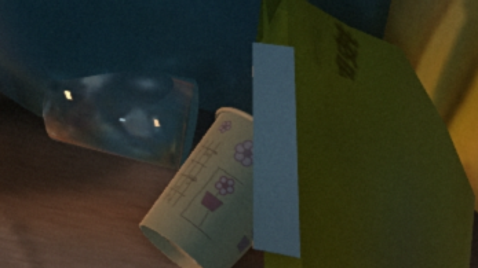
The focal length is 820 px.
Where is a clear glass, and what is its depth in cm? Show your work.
Pixel: (139, 101)
Edge pixels: (44, 96), (195, 126)
Apparent size = sqrt((195 - 44)^2 + (126 - 96)^2) = 154 px
True size ≈ 9.2 cm
Depth = focal length * true size / apparent size = 820 * 9.2 / 154 = 49.0 cm
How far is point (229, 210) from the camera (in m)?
0.451
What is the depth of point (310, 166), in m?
0.250
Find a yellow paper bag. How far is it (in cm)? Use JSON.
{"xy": [353, 191], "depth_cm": 26.6}
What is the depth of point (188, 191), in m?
0.452
